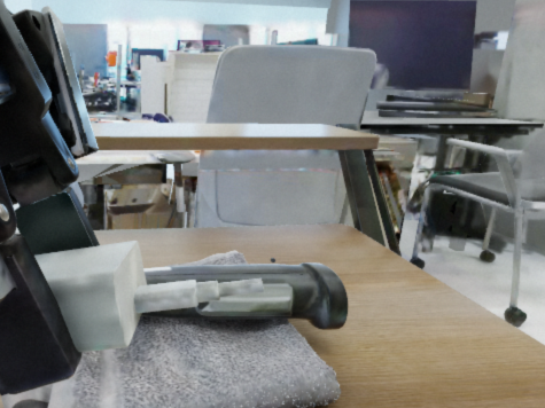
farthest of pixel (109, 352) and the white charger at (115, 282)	pixel (109, 352)
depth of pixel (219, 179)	1240 mm
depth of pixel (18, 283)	85 mm
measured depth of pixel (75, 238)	127 mm
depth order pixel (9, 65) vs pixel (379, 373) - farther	pixel (379, 373)
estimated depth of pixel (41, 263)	114 mm
